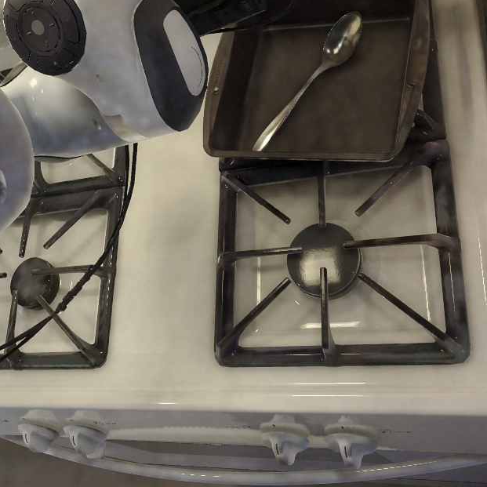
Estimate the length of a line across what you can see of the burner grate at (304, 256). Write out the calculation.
True size ~ 25.3 cm
Opposite edges: (216, 260), (461, 251)
Size in the image = sqrt((461 - 216)**2 + (260 - 251)**2) = 245 px
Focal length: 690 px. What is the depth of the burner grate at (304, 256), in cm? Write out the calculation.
Depth = focal length * true size / size in the image = 690 * 25.3 / 245 = 71.3 cm
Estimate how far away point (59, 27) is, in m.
0.47
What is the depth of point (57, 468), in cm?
181.3
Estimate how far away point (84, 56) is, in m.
0.48
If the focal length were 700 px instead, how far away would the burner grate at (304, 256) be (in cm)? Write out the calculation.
Depth = focal length * true size / size in the image = 700 * 25.3 / 245 = 72.3 cm
